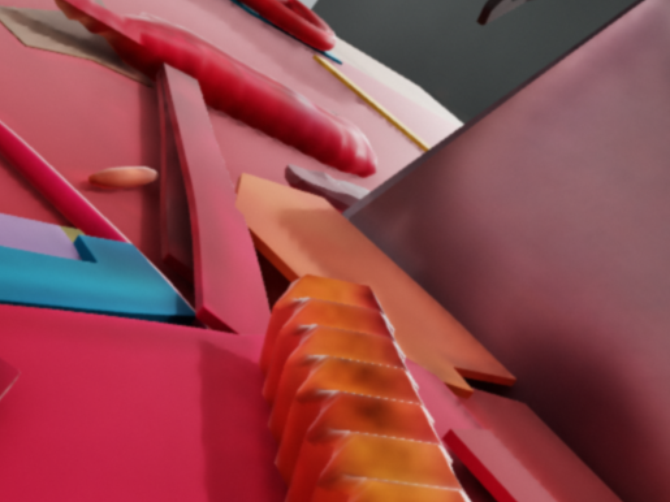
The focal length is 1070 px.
The surface at column 214, row 416 is how far from the camera? [m] 0.111 m.
Guess how far the surface at column 161, row 471 is from the lens. [m] 0.096 m.
farther from camera: the surface at column 47, row 281 than the surface at column 605, row 345? True or false? False.
am i right that the surface at column 458, row 410 is further from camera than the surface at column 177, row 489
True or false? True.
Can you estimate how far the surface at column 458, row 410 is from the surface at column 161, row 471? [m] 0.078 m.
Along the viewing direction, how far away is the surface at column 351, row 427? [m] 0.100 m.
need distance the surface at column 47, row 281 to the surface at column 351, row 427
[m] 0.042 m.
